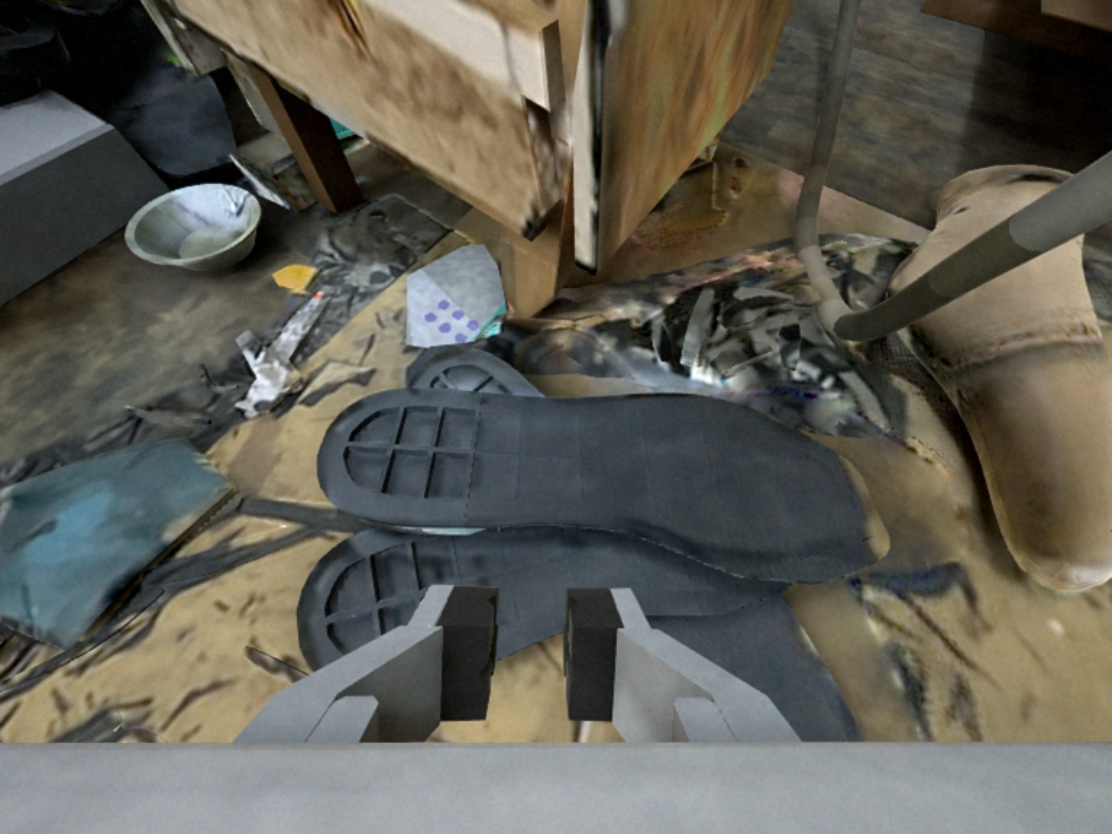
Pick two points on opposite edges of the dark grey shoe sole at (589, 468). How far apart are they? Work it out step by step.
True size ≈ 29.1 cm
Edges: (326, 433), (874, 506)
Size in the image = √((874 - 326)² + (506 - 433)²) = 553 px
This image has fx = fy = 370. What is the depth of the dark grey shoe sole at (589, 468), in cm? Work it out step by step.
Distance from the camera = focal length × true size / size in the image = 370 × 29.1 / 553 = 19.5 cm
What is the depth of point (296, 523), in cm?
19.4
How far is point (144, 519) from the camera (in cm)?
18.1
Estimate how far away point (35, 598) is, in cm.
16.3
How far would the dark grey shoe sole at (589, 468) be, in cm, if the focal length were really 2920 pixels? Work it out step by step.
Distance from the camera = focal length × true size / size in the image = 2920 × 29.1 / 553 = 153.7 cm
